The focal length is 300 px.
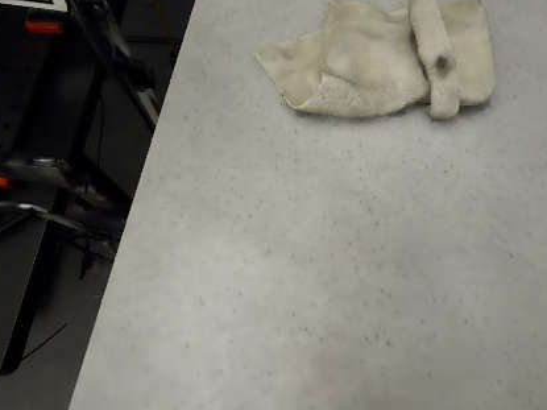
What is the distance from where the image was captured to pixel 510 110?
30.7cm

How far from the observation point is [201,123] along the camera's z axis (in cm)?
30.7

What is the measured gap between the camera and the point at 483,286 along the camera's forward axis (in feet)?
0.744

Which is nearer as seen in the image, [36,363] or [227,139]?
[227,139]

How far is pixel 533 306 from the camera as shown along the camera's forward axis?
0.714ft

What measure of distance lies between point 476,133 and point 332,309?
0.753ft

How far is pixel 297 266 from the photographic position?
0.241 metres

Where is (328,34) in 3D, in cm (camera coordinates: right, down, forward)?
(6.1, -17.3, 33.8)

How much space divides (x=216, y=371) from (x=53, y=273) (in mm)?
1184

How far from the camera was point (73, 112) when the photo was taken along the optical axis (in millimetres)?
380

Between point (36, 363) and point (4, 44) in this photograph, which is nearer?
point (4, 44)

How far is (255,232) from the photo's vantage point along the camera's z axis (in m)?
0.256

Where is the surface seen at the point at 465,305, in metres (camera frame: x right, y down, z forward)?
(0.156, 0.082, 0.221)

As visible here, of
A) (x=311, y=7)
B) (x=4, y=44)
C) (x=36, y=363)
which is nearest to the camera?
(x=311, y=7)

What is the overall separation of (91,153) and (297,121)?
4.251 feet

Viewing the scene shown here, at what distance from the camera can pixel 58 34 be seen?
422 mm

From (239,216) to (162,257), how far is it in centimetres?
6.8
